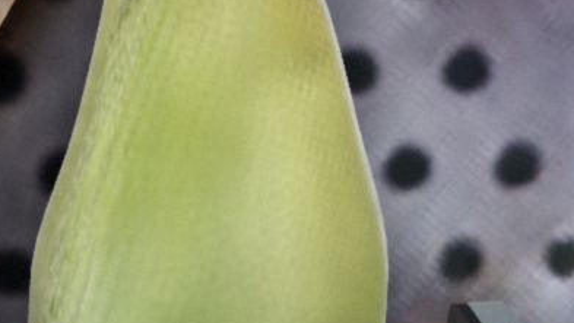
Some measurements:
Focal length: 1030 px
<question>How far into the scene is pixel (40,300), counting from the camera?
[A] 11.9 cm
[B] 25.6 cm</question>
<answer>[A] 11.9 cm</answer>
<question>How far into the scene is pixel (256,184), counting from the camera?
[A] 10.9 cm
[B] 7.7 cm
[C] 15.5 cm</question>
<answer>[A] 10.9 cm</answer>
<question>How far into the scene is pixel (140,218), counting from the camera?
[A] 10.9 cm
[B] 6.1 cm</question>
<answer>[A] 10.9 cm</answer>
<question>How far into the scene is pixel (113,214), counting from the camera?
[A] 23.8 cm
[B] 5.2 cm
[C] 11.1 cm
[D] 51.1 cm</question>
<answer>[C] 11.1 cm</answer>
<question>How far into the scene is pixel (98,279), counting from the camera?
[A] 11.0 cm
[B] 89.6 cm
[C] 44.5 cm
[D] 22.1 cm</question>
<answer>[A] 11.0 cm</answer>
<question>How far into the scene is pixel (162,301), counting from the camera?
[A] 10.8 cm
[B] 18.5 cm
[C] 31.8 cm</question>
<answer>[A] 10.8 cm</answer>
